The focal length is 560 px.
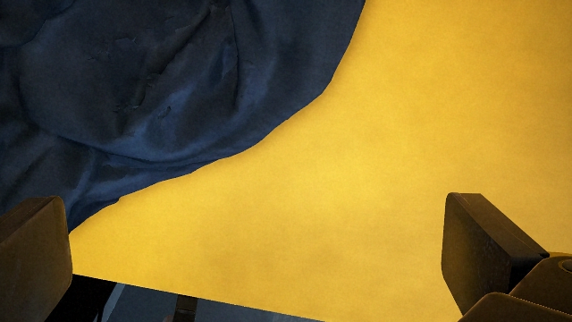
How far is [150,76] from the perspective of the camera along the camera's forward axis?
0.331m

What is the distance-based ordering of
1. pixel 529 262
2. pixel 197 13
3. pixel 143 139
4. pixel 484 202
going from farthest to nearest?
pixel 143 139
pixel 197 13
pixel 484 202
pixel 529 262

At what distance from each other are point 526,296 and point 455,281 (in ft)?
0.149

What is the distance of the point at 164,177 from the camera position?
0.357 metres

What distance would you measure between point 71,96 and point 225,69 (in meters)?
0.095

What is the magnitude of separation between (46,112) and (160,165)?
75 millimetres

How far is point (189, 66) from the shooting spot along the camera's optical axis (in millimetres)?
328

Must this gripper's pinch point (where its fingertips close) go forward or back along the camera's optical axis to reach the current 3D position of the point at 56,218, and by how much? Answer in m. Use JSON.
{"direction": "back", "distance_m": 0.021}

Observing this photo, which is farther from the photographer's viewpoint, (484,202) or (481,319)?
(484,202)

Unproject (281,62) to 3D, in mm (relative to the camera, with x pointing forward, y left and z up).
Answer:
(325, 2, 58)

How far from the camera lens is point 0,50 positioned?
0.323 meters

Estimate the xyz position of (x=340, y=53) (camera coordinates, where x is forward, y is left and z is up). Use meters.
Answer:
(0.325, -0.032, 0.063)

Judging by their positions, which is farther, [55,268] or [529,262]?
[55,268]

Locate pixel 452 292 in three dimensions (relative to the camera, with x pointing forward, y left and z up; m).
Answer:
(0.121, -0.036, -0.029)

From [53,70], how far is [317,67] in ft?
0.517

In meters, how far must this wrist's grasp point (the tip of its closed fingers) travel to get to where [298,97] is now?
0.201

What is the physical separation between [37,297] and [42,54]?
255mm

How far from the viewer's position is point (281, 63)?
0.326m

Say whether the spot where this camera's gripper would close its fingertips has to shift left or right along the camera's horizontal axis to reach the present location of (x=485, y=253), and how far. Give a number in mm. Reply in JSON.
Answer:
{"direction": "right", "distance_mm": 43}

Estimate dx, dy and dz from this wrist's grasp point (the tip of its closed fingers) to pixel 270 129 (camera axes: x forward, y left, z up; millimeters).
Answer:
(201, 2, 34)

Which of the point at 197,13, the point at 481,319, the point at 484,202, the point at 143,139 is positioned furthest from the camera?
the point at 143,139

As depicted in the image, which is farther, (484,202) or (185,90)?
(185,90)

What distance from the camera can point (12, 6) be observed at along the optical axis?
1.029 feet

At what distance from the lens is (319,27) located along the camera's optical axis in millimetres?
317

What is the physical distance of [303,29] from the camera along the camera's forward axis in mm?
317

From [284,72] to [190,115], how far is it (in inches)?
2.50

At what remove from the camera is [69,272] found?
127 millimetres
